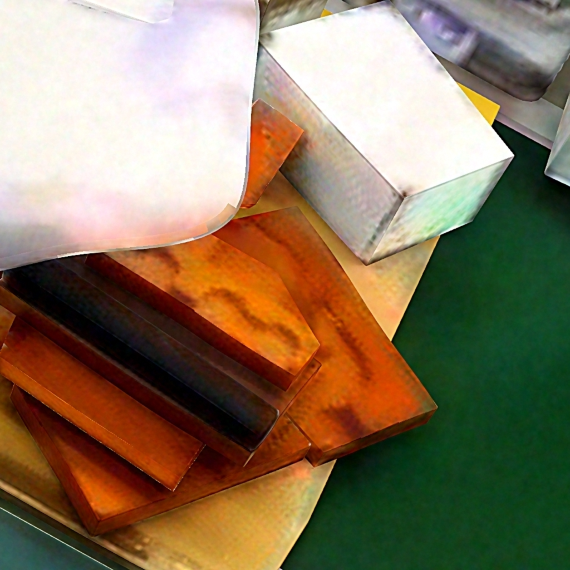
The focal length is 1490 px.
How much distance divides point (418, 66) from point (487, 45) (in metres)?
0.121

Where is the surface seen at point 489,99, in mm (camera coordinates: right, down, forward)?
(133, -121, 971)

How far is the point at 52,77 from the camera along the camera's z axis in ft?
2.370

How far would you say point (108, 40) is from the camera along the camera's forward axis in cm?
75.7

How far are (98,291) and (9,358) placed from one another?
0.050m

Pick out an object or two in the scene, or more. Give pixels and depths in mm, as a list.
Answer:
- small white box [413, 165]: 811 mm
- black bar [130, 343]: 665 mm

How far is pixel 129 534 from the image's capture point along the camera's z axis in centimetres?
67.1

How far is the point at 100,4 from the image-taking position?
30.42 inches

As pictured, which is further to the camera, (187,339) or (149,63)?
(149,63)

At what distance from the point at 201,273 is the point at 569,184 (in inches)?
13.31

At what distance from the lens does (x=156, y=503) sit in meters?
0.670

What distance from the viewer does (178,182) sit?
68.4cm

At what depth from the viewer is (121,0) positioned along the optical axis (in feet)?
2.561

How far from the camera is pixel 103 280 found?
0.702 meters

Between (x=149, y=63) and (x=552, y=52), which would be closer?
(x=149, y=63)

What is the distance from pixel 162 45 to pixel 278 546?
0.261 metres

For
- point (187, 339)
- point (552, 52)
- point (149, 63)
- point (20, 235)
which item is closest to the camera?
point (20, 235)

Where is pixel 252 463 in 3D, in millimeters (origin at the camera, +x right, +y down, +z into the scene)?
(-15, 85, 702)
